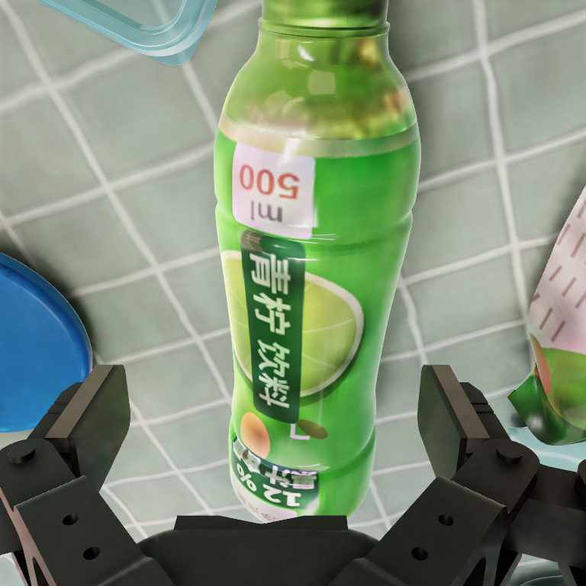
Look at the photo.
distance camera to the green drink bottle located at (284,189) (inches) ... 5.7
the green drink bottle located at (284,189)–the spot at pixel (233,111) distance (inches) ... 1.1
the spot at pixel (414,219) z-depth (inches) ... 8.4
